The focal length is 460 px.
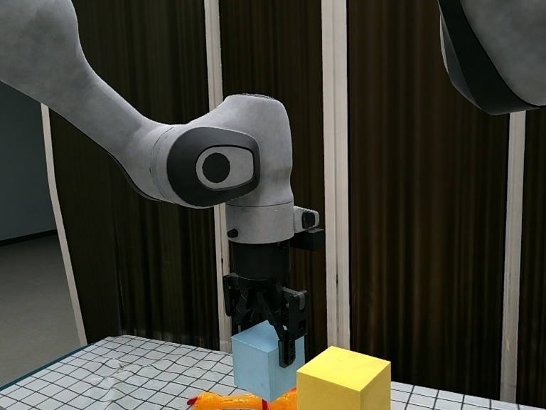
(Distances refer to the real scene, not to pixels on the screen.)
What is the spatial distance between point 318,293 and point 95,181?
807 millimetres

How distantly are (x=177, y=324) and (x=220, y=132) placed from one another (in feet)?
4.068

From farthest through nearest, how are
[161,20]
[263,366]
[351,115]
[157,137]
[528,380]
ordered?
1. [161,20]
2. [528,380]
3. [351,115]
4. [263,366]
5. [157,137]

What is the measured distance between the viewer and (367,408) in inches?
17.19

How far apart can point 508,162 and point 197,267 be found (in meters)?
1.032

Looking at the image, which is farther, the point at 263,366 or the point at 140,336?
the point at 140,336

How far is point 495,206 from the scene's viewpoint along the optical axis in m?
1.319

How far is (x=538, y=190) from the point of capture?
1.248 meters

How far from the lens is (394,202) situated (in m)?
1.156

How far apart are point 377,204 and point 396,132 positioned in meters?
0.182

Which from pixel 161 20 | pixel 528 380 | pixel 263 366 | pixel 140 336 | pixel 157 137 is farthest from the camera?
pixel 140 336

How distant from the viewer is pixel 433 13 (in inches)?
45.21

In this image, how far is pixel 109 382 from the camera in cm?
100.3

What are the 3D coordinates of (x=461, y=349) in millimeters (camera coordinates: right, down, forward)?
(535, 411, 1317)

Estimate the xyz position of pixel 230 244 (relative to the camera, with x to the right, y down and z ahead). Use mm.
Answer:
(-145, 135, 1589)

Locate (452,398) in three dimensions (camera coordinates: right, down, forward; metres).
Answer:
(0.350, 0.378, 0.903)

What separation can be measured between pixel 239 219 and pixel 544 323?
1.082 metres

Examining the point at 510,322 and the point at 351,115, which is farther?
the point at 510,322

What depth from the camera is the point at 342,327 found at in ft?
3.707

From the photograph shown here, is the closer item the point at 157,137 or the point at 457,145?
the point at 157,137

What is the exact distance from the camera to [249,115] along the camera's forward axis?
53.3cm

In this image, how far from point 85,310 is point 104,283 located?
10.6cm

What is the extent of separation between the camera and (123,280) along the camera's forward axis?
5.065ft
